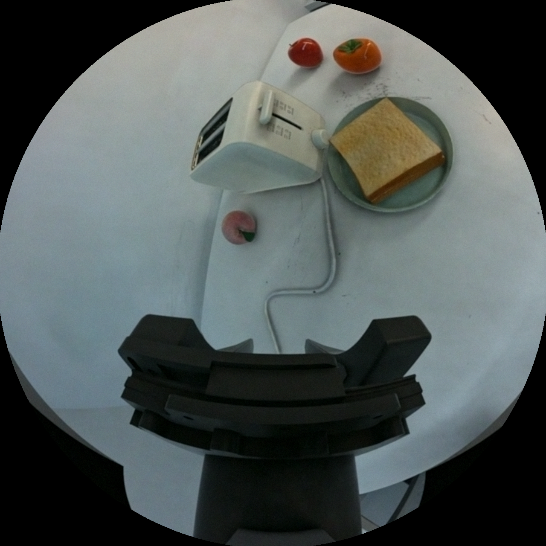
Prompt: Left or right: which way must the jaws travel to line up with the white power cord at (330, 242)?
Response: right

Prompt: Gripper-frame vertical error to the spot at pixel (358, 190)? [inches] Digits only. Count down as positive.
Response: -4.5

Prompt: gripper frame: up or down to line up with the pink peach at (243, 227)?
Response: up

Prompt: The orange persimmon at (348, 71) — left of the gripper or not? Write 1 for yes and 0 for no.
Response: 0

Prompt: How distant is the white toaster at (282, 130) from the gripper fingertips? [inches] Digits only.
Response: 9.4

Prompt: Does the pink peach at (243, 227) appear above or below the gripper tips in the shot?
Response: above

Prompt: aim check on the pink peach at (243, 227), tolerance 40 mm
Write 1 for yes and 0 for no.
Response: 0

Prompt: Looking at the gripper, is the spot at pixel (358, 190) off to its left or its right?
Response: right

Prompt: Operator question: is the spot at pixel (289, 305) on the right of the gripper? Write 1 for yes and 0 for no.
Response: 1

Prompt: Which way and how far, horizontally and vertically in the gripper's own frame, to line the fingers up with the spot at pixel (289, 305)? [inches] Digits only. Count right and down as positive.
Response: (0.8, 3.7)

